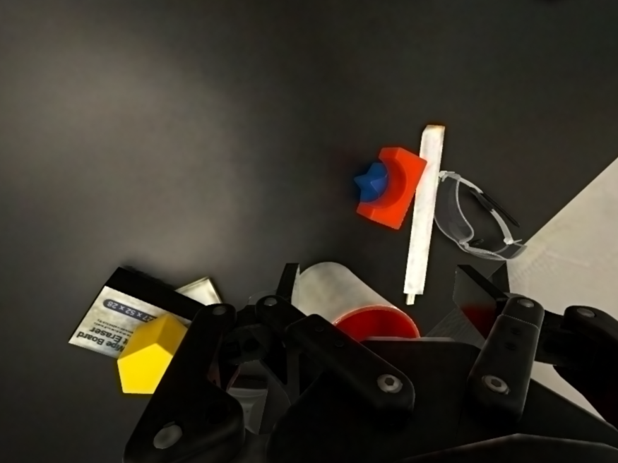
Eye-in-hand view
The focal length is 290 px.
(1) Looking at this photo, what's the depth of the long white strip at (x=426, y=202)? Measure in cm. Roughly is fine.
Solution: I'd say 31 cm.
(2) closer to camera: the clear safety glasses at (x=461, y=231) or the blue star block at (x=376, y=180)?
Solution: That would be the blue star block.
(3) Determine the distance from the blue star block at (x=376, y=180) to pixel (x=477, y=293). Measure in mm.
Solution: About 141 mm apart.
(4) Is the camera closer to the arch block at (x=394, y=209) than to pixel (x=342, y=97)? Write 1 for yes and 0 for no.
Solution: 1
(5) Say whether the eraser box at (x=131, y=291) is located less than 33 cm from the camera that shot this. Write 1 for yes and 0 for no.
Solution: 1
